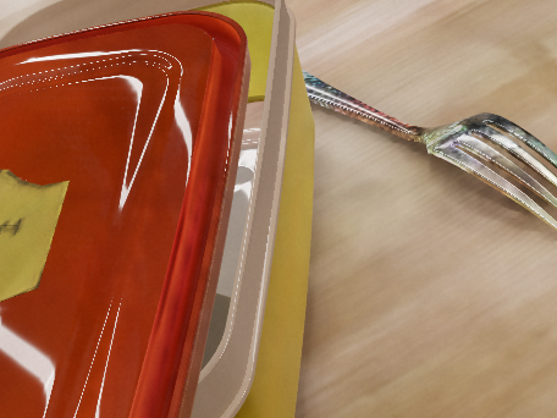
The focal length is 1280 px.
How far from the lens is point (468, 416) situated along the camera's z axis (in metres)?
0.36

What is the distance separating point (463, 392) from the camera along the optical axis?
1.206 ft

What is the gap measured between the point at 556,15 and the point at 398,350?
0.19 m

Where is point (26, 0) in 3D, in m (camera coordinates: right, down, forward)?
(-0.132, -0.109, 0.679)

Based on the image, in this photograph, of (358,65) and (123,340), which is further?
(358,65)

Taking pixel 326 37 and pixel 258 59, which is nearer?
pixel 258 59

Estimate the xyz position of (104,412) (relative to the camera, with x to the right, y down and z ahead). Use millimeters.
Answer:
(-37, 44, 276)

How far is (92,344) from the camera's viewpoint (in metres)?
0.30

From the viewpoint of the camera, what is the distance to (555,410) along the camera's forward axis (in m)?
0.35

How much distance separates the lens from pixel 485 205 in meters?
0.43

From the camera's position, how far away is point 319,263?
0.43 m

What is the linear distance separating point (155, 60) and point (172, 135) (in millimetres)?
49

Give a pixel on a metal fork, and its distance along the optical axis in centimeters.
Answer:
(442,138), 44.2 centimeters

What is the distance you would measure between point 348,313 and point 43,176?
0.11 meters

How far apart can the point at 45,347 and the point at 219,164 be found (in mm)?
84

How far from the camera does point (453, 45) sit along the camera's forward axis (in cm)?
52.3

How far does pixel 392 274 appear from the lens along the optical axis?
1.374 feet

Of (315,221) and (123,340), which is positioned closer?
(123,340)
